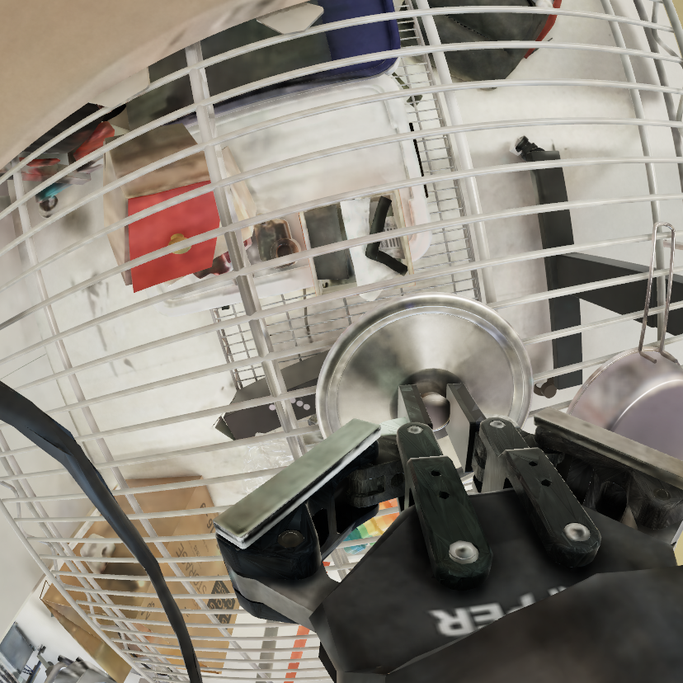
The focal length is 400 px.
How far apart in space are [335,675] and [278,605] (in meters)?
0.021

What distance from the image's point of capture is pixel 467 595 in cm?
6.2

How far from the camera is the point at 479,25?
0.600 meters

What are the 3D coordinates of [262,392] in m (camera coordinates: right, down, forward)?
(-0.149, 0.094, 0.739)

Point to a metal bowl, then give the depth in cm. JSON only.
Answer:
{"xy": [653, 412], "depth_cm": 14.9}

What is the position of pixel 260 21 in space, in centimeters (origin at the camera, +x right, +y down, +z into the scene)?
(-3.8, -13.9, 13.3)

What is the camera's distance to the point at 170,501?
94.7cm

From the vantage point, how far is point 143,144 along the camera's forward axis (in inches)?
12.42

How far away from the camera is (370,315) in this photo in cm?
15.8

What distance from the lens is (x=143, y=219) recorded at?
303 millimetres

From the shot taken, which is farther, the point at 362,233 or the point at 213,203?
the point at 362,233

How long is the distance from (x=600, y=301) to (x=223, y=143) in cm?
68.4

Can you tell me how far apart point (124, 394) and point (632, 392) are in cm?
25.2

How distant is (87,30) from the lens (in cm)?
10.6

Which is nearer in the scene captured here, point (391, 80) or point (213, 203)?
point (213, 203)

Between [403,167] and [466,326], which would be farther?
[403,167]

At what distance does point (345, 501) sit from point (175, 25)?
0.198 metres

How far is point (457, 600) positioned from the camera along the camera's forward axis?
0.061m
